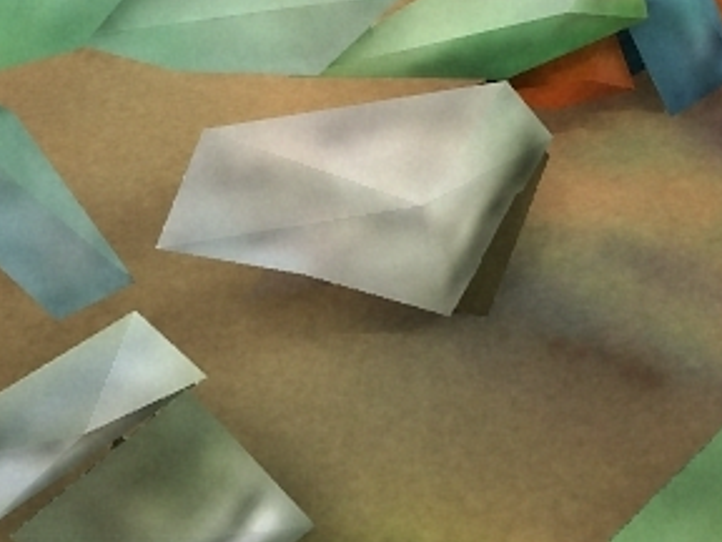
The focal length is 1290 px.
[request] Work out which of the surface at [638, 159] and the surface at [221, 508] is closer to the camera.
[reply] the surface at [221, 508]
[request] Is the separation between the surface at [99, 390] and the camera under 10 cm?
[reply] no
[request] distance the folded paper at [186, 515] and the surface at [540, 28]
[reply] around 12.6 cm
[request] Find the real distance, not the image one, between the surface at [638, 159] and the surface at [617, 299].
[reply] around 4.4 cm
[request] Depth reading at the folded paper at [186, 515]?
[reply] around 22.9 cm
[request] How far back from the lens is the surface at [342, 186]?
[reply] around 25.0 cm
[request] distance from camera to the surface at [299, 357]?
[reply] around 27.9 cm
